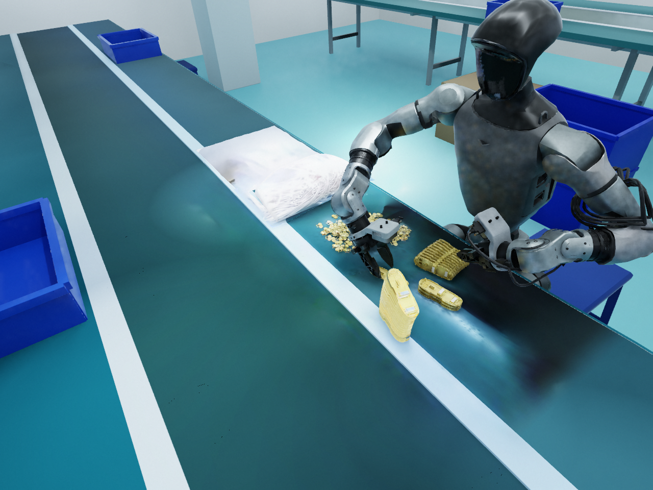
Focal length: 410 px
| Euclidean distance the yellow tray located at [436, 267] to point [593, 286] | 702 millimetres |
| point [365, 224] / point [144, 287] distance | 537 millimetres |
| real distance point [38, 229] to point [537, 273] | 1304 millimetres |
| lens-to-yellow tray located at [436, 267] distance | 918 millimetres |
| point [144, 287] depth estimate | 953 millimetres |
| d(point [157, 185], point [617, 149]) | 1962 millimetres |
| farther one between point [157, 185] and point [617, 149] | point [617, 149] |
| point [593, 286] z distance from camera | 1283 millimetres |
